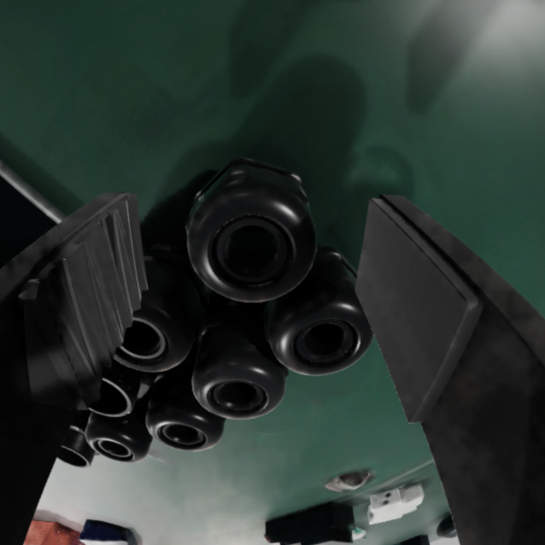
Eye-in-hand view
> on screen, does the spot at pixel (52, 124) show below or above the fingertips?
above
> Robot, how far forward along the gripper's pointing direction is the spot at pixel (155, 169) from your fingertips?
5.4 cm
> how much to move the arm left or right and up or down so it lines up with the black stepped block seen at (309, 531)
right 7.2 cm, down 35.6 cm
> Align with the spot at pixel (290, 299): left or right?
right
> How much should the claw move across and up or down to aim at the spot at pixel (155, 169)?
left 4.0 cm, up 0.9 cm
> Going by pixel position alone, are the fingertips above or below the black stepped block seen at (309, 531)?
above
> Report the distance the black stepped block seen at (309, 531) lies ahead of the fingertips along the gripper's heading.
2.5 cm
